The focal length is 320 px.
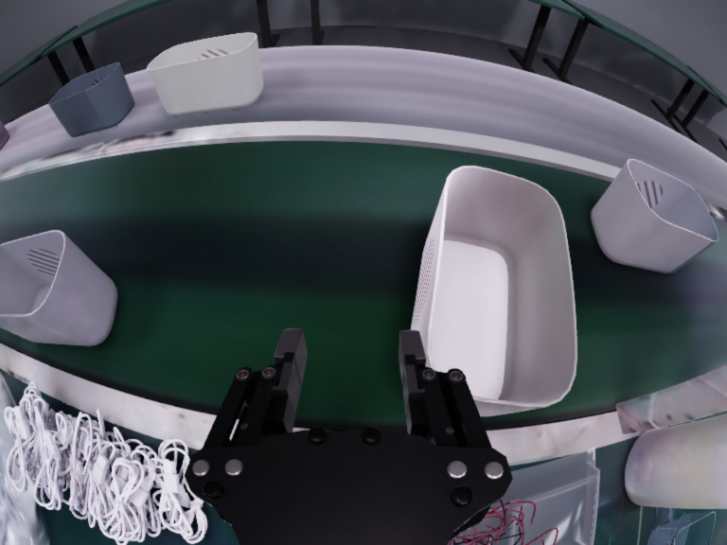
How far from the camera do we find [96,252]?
350mm

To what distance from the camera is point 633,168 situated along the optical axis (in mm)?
327

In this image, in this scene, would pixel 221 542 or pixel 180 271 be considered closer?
pixel 221 542

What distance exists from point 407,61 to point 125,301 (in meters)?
0.693

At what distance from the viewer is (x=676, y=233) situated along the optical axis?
272 mm

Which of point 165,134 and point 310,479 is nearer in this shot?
point 310,479

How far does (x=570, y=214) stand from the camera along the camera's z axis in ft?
1.330

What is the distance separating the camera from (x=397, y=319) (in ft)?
1.063

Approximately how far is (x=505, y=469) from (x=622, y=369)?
37.1 cm

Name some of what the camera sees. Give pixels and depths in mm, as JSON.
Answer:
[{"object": "white open-topped container", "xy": [523, 322], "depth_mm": 293}, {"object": "light grey container", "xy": [640, 236], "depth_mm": 303}]

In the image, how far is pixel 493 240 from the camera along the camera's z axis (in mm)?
358

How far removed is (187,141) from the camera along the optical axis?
1.479 feet

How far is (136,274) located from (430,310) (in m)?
0.356

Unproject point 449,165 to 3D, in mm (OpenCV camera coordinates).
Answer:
(124, -155, 435)

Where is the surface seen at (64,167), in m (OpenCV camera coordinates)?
(-0.632, -0.221, 0.442)

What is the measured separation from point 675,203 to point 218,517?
760mm

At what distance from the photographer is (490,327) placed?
1.043 ft

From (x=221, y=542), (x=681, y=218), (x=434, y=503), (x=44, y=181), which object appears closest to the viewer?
(x=434, y=503)
